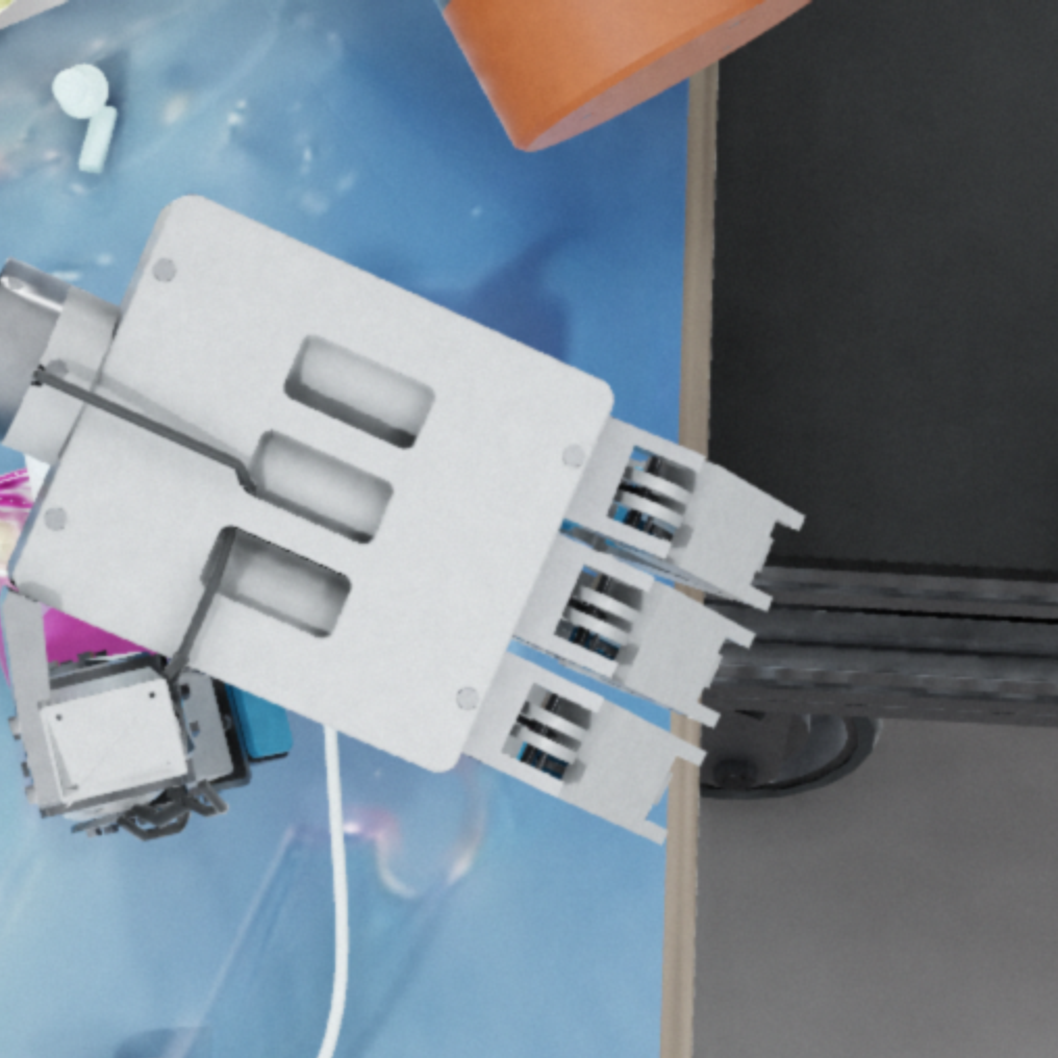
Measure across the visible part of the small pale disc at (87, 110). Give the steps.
Real span ~ 3.0 cm
Endpoints: (73, 67), (105, 160)
Span in the image = sqrt((105 - 73)**2 + (160 - 67)**2) = 98 px
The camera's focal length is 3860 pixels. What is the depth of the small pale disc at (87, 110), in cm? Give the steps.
Distance from the camera = focal length * real span / span in the image = 3860 * 3.0 / 98 = 118.2 cm
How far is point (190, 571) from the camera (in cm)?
89.6
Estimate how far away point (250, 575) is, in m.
0.904
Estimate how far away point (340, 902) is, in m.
1.022
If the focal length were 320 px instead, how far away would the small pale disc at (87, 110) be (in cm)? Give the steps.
Distance from the camera = focal length * real span / span in the image = 320 * 3.0 / 98 = 9.8 cm
